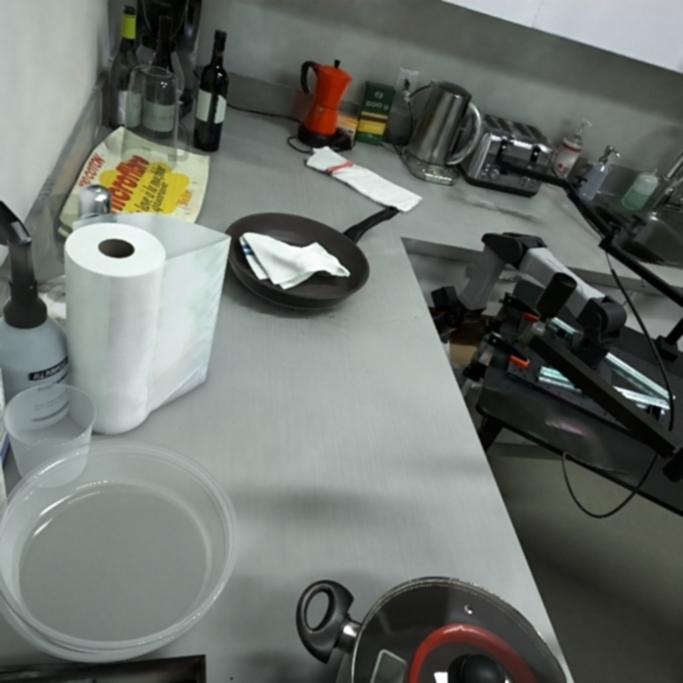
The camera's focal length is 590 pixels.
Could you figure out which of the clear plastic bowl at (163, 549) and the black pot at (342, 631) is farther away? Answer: The clear plastic bowl.
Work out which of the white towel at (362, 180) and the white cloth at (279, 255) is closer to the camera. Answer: The white cloth.
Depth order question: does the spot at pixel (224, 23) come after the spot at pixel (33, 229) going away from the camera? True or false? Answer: True.
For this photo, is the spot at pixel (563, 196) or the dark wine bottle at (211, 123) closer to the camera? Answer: The dark wine bottle at (211, 123).
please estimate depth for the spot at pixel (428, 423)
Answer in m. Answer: Roughly 1.04 m.
